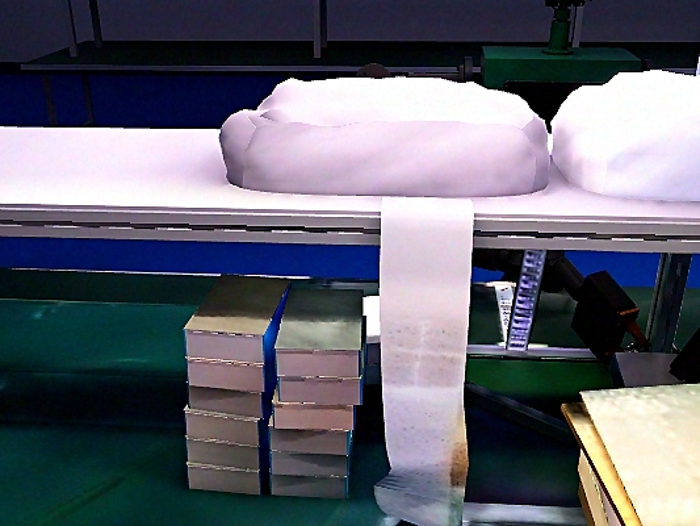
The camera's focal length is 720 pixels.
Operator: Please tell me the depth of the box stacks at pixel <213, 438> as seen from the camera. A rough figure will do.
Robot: 40 inches
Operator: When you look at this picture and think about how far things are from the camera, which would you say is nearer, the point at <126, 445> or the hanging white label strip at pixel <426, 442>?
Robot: the hanging white label strip at pixel <426, 442>
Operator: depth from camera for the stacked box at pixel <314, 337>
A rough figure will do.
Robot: 37 inches
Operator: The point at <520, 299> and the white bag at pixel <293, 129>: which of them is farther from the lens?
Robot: the point at <520, 299>
